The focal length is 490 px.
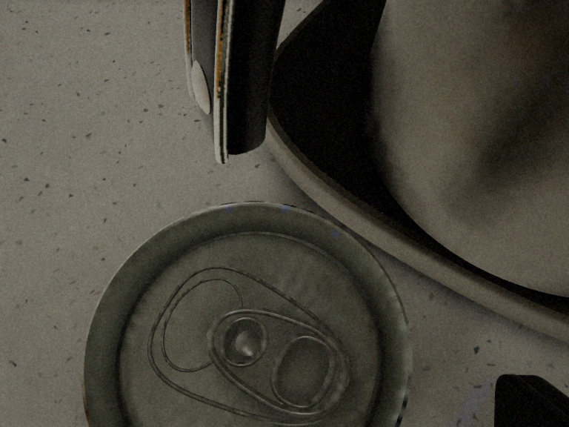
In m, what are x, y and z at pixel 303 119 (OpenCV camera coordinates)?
(0.008, -0.037, 0.195)

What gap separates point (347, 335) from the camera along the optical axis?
79mm

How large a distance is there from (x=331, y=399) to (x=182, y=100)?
182 mm

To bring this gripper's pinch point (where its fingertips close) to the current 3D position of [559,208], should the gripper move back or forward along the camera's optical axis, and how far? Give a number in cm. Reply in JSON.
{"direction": "forward", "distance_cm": 2.8}

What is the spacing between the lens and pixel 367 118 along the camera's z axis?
0.558 feet

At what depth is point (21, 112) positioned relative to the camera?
0.736 ft

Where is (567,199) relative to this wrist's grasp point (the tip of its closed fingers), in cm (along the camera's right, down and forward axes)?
(7.7, -3.8, 2.6)

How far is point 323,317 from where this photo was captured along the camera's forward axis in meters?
0.08

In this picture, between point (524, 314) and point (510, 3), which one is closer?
point (510, 3)

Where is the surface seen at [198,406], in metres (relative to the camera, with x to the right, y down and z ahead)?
(-0.013, 0.029, 0.073)

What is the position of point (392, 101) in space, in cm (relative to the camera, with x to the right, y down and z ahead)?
(3.2, -3.3, 14.6)

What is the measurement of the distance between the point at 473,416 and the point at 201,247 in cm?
11.5

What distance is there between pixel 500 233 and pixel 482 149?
0.088ft

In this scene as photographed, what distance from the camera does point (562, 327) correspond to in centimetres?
15.5

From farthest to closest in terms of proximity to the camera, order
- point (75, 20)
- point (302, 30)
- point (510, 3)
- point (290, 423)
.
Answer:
point (75, 20), point (302, 30), point (510, 3), point (290, 423)

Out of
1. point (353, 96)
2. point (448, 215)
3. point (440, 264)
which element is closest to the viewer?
point (448, 215)

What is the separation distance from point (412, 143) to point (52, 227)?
0.461ft

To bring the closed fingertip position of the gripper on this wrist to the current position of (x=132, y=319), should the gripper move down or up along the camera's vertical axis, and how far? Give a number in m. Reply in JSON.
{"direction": "up", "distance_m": 0.017}

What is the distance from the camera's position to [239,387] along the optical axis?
0.07m

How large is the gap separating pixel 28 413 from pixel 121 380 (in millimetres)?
104

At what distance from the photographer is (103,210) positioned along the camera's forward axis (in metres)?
0.20

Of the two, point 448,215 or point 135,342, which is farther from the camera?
point 448,215

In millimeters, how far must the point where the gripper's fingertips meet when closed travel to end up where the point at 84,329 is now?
101

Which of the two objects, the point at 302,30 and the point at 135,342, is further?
the point at 302,30

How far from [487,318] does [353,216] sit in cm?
5.8

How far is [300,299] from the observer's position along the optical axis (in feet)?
0.27

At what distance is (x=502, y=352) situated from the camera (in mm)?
164
